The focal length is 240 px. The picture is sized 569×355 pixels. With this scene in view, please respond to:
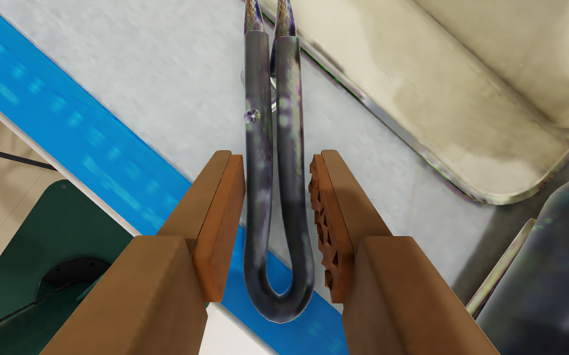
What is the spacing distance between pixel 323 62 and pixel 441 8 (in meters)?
0.044

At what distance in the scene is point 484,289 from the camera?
0.096 m

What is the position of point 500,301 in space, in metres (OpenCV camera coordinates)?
(0.066, 0.038, 0.076)

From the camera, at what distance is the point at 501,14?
7.7 centimetres

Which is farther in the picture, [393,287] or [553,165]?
[553,165]

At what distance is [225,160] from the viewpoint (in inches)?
2.35

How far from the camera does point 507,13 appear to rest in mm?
76

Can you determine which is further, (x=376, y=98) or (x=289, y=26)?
(x=376, y=98)

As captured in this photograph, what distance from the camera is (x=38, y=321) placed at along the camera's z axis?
431 millimetres

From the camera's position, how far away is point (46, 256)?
0.576 m

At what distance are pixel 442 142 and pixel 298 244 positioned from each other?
0.072 metres

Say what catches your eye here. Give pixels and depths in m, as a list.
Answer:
- dark grey thread snips (292, 125): 0.067 m

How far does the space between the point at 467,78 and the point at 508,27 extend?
1.8 cm

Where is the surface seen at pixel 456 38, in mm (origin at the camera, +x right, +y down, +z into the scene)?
(65, -53, 93)

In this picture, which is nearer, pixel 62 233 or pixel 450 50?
pixel 450 50

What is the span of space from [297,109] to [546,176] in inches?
4.15

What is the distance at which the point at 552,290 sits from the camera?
0.066 m

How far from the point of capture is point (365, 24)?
0.303 ft
